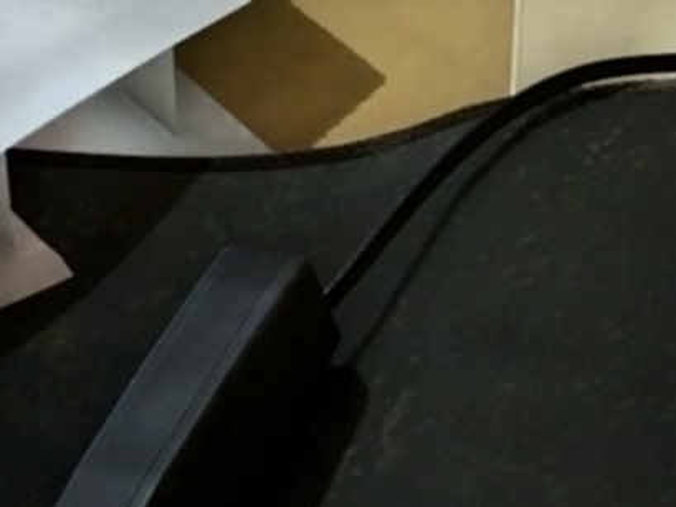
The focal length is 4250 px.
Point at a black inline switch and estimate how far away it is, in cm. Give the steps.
Pixel: (223, 408)
Edges: (130, 384), (265, 468)
Size in the image = √((265 − 130)² + (468 − 384)²) = 159 px
Real size ≈ 2.4 cm
Depth = focal length × real size / size in the image = 4250 × 2.4 / 159 = 64.2 cm
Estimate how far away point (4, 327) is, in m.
0.640
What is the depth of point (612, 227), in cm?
63.2
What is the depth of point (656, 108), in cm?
64.6
